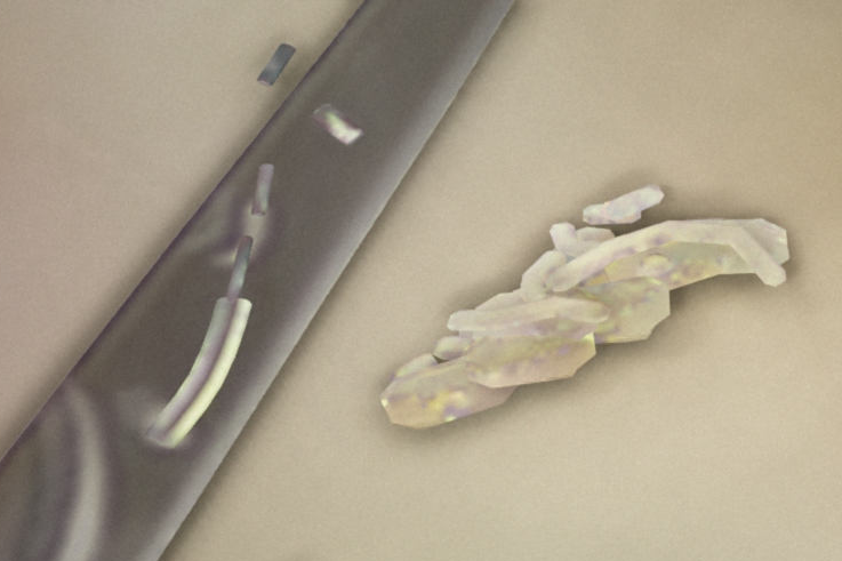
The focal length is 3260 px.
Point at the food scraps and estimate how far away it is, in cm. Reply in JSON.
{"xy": [603, 273], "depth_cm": 42.6}
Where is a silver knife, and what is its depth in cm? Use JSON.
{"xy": [347, 131], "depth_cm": 44.0}
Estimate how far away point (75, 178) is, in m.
0.443
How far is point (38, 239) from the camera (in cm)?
43.8
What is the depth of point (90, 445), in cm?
41.2
